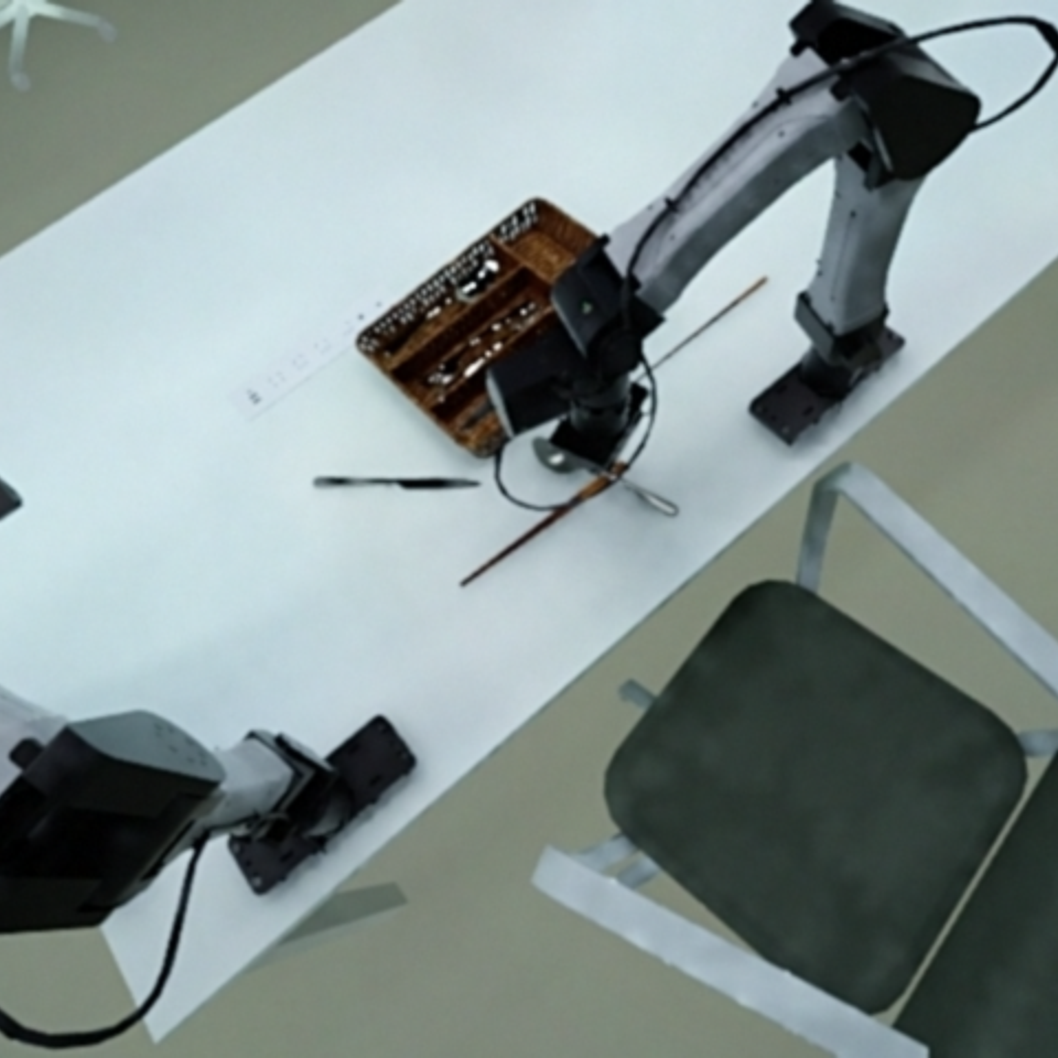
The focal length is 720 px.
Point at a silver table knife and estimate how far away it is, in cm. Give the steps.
Position in the image: (318, 483)
Endpoints: (311, 483), (482, 483)
Size in the image = 482 - 311 = 171 px
True size ≈ 21.7 cm
Depth = focal length · true size / size in the image = 720 · 21.7 / 171 = 91.4 cm
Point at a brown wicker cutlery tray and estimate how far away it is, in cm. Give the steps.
Position in the image: (541, 243)
Endpoints: (416, 405), (584, 225)
Size in the image = √((584 - 416)² + (405 - 225)²) = 246 px
True size ≈ 33.5 cm
Depth = focal length · true size / size in the image = 720 · 33.5 / 246 = 98.0 cm
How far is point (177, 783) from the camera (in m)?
0.36
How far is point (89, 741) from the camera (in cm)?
31.5
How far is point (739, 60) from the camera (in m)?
1.11
